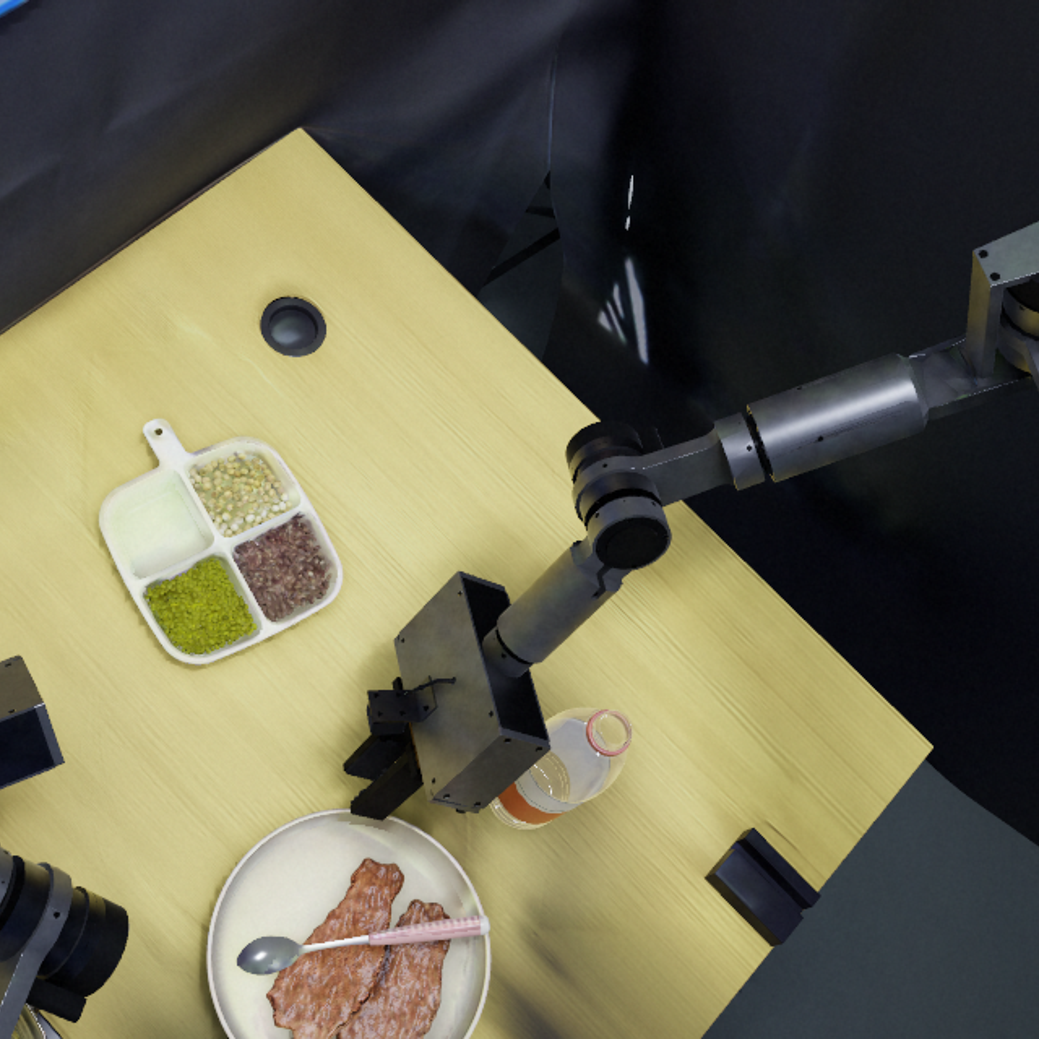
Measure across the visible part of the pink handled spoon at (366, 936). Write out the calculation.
Actual size ≈ 18.6 cm
Opposite edges: (237, 961), (482, 915)
Size in the image = √((482 − 237)² + (961 − 915)²) = 249 px
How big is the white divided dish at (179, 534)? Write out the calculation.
Actual size ≈ 20.7 cm
Opposite edges: (156, 418), (266, 637)
Size in the image = √((266 − 156)² + (637 − 418)²) = 245 px
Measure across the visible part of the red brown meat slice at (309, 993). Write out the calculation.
Actual size ≈ 8.0 cm
Opposite edges: (266, 997), (374, 989)
Size in the image = √((374 − 266)² + (997 − 989)²) = 108 px
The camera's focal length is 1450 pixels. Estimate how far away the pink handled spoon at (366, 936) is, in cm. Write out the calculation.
Depth = focal length × actual size ÷ size in the image = 1450 × 18.6 ÷ 249 = 108.3 cm
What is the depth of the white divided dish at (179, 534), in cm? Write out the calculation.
Depth = focal length × actual size ÷ size in the image = 1450 × 20.7 ÷ 245 = 122.5 cm
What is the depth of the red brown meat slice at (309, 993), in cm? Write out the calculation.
Depth = focal length × actual size ÷ size in the image = 1450 × 8.0 ÷ 108 = 107.4 cm
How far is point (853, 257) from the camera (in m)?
1.499
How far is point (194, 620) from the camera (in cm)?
116.0
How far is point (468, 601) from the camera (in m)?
1.006
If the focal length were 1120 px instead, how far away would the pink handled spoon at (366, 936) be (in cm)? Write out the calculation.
Depth = focal length × actual size ÷ size in the image = 1120 × 18.6 ÷ 249 = 83.7 cm
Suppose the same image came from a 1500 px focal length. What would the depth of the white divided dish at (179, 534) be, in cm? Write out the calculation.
Depth = focal length × actual size ÷ size in the image = 1500 × 20.7 ÷ 245 = 126.7 cm
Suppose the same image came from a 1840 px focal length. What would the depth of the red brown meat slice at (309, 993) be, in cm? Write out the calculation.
Depth = focal length × actual size ÷ size in the image = 1840 × 8.0 ÷ 108 = 136.3 cm
